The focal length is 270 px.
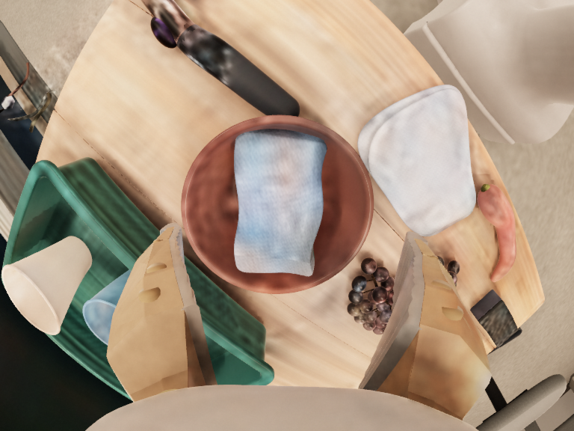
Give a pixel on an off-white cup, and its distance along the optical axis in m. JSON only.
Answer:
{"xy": [39, 296], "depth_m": 0.224}

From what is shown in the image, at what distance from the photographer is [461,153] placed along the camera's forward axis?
0.772 ft

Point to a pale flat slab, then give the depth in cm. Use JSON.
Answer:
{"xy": [437, 145], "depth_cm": 23.5}

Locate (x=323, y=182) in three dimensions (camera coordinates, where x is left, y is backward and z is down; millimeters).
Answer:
(-34, -252, -30)

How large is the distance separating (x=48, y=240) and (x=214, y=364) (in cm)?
30.0

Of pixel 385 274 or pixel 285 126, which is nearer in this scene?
pixel 285 126

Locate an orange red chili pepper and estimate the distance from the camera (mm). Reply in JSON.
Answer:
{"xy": [492, 207], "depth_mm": 236}

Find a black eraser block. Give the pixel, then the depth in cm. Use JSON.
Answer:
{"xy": [498, 316], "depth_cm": 30.2}

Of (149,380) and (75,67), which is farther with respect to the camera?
(75,67)

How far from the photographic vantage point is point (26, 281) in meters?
0.21

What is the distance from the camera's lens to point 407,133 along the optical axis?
0.23 meters

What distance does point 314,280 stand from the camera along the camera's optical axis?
230 millimetres

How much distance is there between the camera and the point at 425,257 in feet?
0.33

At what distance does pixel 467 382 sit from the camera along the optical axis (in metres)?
0.05

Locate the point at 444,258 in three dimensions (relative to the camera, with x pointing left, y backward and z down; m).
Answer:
(-0.194, -0.295, 0.053)

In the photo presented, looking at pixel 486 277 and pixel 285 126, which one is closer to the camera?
pixel 285 126

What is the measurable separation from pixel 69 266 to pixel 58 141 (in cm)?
14.7

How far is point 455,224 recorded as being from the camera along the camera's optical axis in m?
0.28

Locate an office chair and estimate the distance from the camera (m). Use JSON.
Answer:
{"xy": [523, 408], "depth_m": 0.448}

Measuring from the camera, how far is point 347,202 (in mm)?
233

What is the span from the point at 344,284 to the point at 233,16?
30.3cm

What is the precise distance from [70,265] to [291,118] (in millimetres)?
286

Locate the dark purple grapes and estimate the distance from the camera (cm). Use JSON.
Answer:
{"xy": [364, 309], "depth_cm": 30.0}
